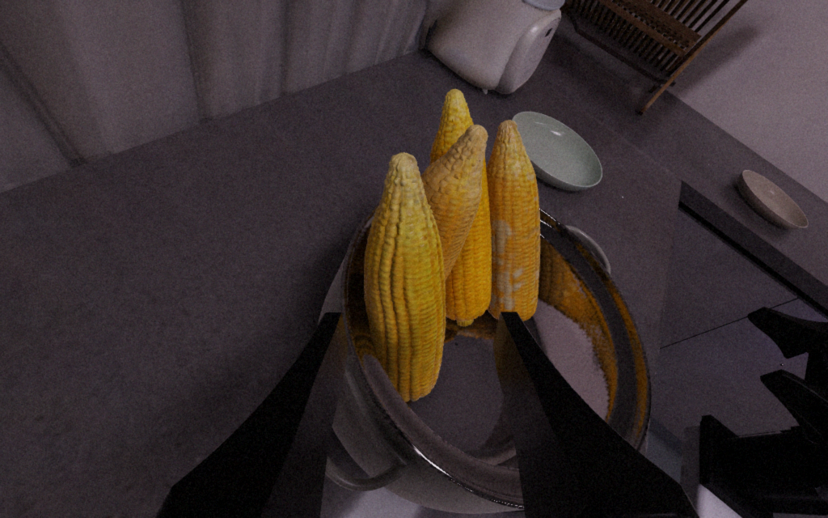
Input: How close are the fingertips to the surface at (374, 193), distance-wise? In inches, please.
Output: 13.5 in.
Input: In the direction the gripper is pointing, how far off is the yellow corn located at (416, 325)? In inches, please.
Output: 1.8 in.
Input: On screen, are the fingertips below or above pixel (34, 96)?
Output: Below.
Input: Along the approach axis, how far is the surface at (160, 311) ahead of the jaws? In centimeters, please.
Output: 11.1 cm.
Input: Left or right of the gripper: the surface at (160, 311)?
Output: Left.
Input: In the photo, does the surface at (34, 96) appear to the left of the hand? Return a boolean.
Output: True
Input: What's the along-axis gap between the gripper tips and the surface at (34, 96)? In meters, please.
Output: 0.221 m.
